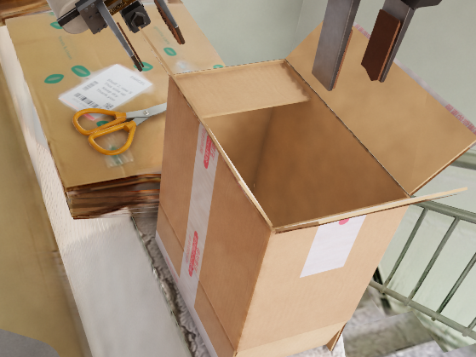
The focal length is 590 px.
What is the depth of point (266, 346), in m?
0.640
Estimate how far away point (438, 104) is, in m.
0.529
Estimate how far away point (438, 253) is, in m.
1.984
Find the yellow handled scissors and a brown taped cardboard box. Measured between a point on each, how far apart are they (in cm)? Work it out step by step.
Yellow handled scissors: at (154, 109), depth ~ 88.9 cm
Brown taped cardboard box: at (312, 194), depth ~ 67.2 cm
Offset in the image plane ~ 23.8 cm
Depth offset = 88.9 - 67.2 = 21.7 cm
Distance = sqrt(offset in the image plane**2 + depth offset**2) = sqrt(23.8**2 + 21.7**2) = 32.2 cm
